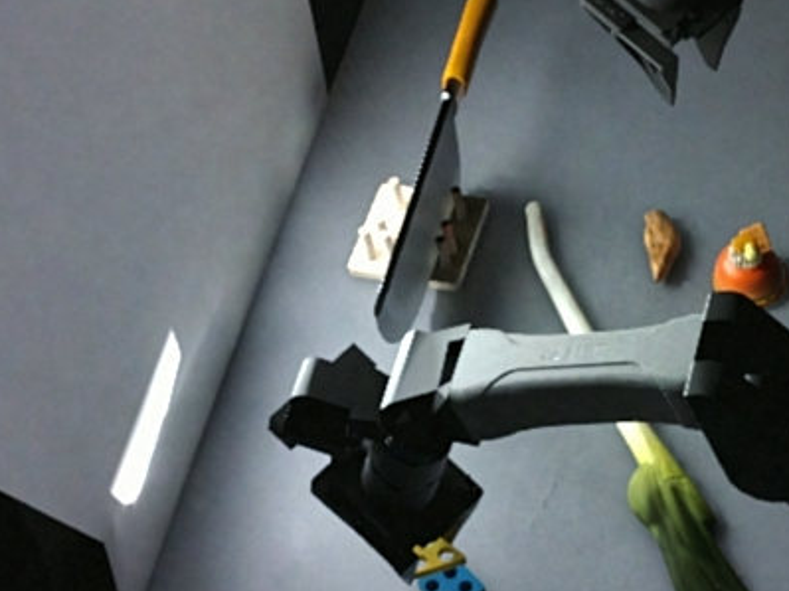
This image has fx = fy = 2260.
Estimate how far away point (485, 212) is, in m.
2.127
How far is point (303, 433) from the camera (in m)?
1.635
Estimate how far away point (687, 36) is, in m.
1.927
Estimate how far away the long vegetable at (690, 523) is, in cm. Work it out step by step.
Real size ≈ 5.3 cm
Edge pixels: (656, 542), (712, 512)
Size in pixels = √((712 − 656)² + (542 − 512)²) = 64 px
Distance from the camera = focal length × real size ÷ size in pixels = 2260 × 5.3 ÷ 64 = 187.2 cm
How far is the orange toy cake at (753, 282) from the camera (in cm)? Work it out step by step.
Real size ≈ 6.8 cm
Edge pixels: (731, 243), (767, 306)
Size in pixels = √((767 − 731)² + (306 − 243)²) = 73 px
Distance from the camera = focal length × real size ÷ size in pixels = 2260 × 6.8 ÷ 73 = 210.5 cm
